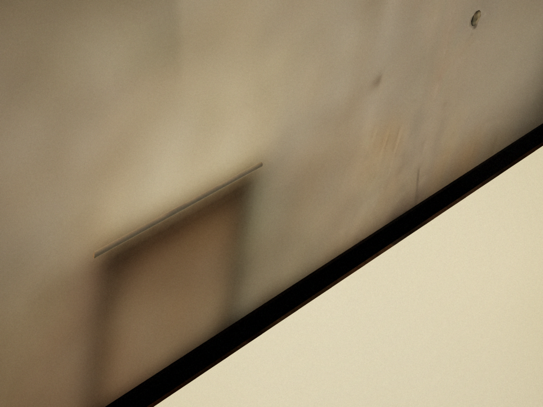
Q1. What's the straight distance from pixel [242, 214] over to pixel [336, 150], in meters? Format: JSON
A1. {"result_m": 0.50}

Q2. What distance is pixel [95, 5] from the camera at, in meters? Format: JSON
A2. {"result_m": 3.69}

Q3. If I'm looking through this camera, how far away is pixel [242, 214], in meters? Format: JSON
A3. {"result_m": 4.75}

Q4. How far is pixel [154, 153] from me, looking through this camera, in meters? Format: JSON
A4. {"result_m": 4.20}

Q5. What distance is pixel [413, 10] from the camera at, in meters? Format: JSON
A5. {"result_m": 5.05}

